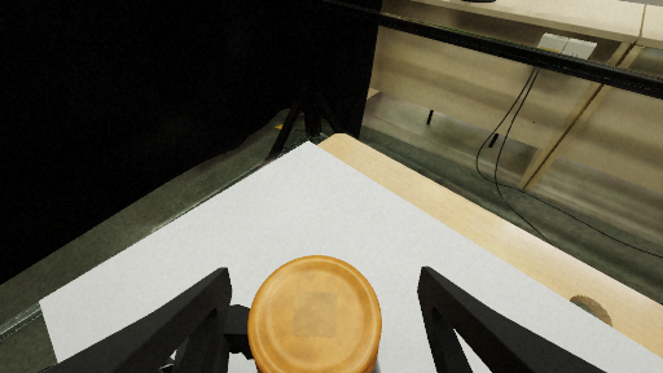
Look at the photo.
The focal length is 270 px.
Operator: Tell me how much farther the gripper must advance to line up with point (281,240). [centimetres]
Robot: 26.9
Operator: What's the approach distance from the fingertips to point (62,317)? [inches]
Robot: 6.3
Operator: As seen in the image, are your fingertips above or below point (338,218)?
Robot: below
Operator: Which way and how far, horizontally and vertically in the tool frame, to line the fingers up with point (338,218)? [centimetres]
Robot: 1.9 to the right, then 16.9 down
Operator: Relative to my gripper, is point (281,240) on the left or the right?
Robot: left
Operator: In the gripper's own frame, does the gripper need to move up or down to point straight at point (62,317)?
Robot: down
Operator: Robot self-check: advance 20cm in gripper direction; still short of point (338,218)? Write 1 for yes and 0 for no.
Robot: 1
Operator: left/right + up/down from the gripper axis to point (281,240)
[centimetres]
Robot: 7.2 to the left, then 18.3 down
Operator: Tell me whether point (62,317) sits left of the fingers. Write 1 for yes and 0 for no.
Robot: 1
